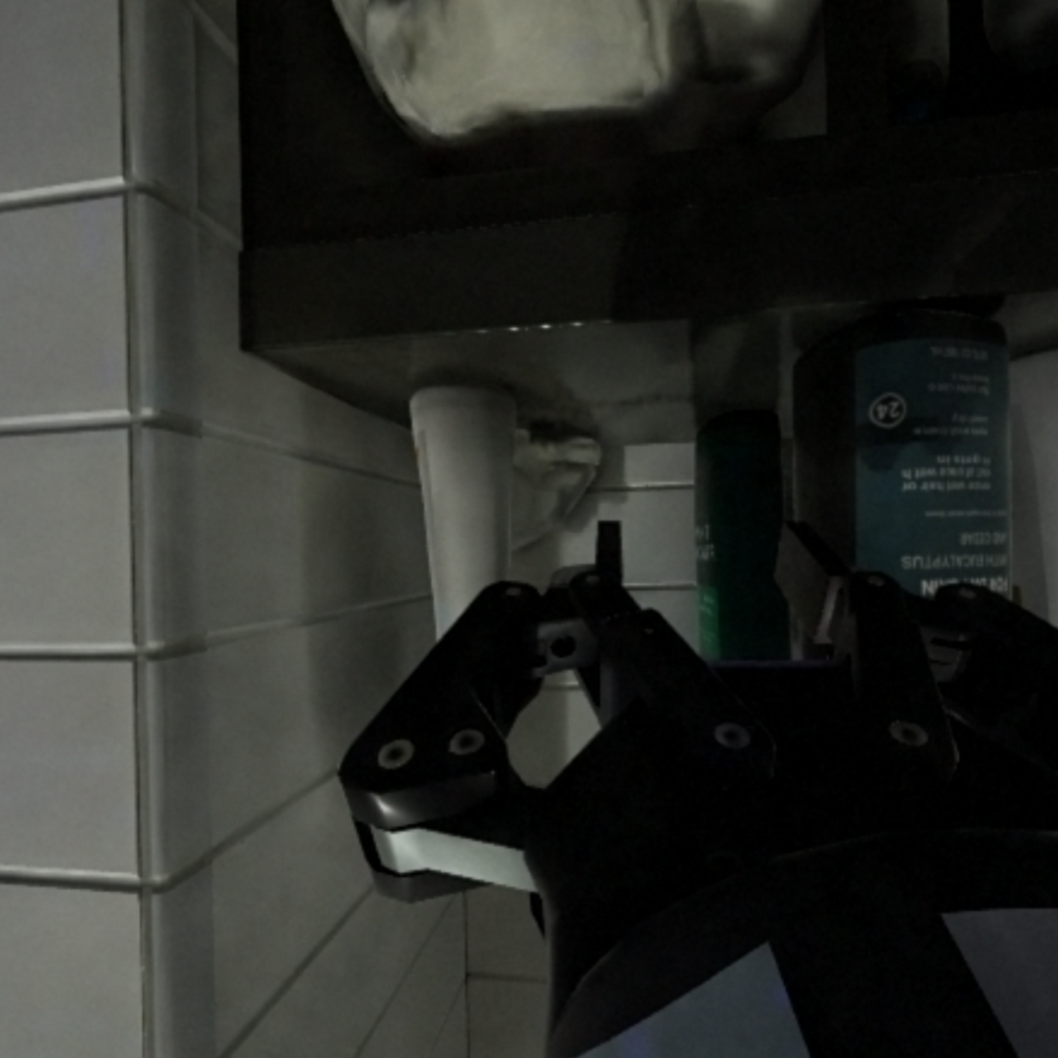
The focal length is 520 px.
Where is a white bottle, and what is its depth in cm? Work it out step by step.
Location: (463, 514)
Endpoints: (424, 512), (510, 502)
Size in pixels = sqrt((510 - 424)^2 + (512 - 502)^2) = 87 px
Physical size: about 3.8 cm
Depth = focal length * physical size / size in pixels = 520 * 3.8 / 87 = 22.7 cm
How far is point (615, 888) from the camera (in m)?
0.06
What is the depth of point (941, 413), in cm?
16.5
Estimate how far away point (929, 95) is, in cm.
28.6
